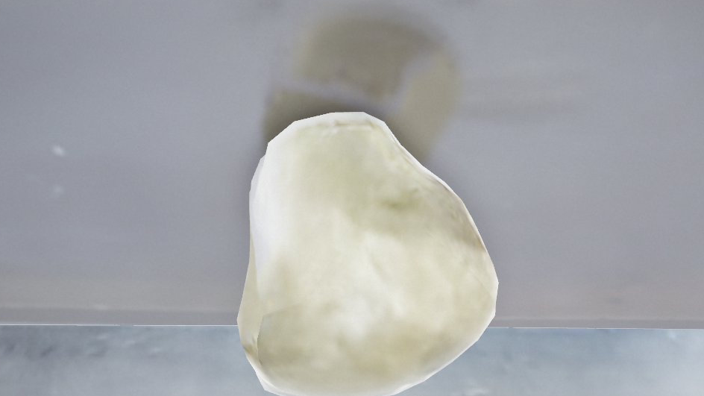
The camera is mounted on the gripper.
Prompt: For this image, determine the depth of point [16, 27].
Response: 139 millimetres.

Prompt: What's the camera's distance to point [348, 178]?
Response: 131 millimetres.

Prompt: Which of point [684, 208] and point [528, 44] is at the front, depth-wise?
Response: Point [528, 44].

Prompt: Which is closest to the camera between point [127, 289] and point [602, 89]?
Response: Point [602, 89].

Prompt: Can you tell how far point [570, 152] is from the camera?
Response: 160 millimetres.

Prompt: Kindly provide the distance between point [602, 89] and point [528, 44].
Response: 20 millimetres.

